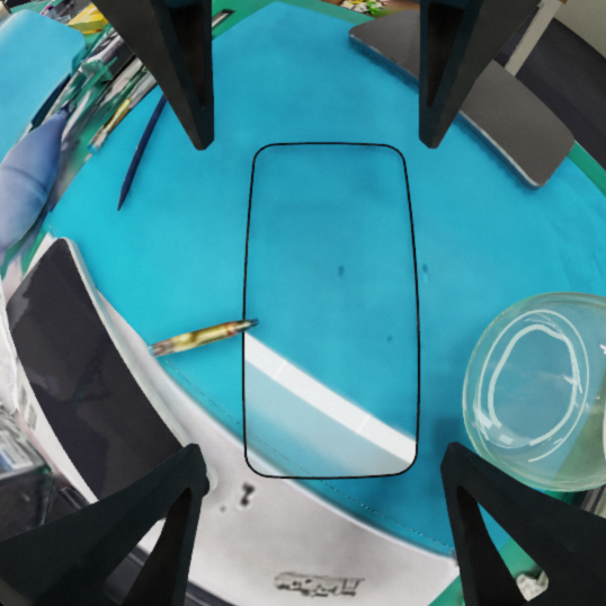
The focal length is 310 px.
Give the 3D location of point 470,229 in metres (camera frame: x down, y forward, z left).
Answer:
(-0.033, 0.122, -0.076)

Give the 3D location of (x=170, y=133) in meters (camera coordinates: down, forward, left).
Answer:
(-0.091, 0.138, 0.073)

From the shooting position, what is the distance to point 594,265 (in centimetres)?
11.6

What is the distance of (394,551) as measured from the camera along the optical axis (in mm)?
106

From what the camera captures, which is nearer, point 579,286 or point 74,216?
point 579,286

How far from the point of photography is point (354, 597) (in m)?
0.103

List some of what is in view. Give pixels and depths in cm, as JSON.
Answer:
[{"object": "dark grey phone", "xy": [520, 132], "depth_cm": 11.9}, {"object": "blue rubber air blower", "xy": [11, 215], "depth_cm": 11.3}, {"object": "white flat slab", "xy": [229, 541], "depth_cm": 11.1}, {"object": "screen protector", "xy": [347, 358], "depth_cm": 11.7}]

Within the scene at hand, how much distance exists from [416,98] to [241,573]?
0.265 m

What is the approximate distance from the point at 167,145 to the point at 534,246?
0.197m

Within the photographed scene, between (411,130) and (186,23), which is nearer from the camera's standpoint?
(186,23)

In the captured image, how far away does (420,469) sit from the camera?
0.111 metres

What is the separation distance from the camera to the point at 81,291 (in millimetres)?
120

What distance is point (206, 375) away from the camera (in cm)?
12.1

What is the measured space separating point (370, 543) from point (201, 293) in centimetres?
13.6

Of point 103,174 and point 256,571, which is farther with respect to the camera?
point 103,174

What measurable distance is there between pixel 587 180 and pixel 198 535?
0.977 ft

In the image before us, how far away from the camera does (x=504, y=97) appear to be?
12.3 cm

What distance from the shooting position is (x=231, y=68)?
14.3 centimetres
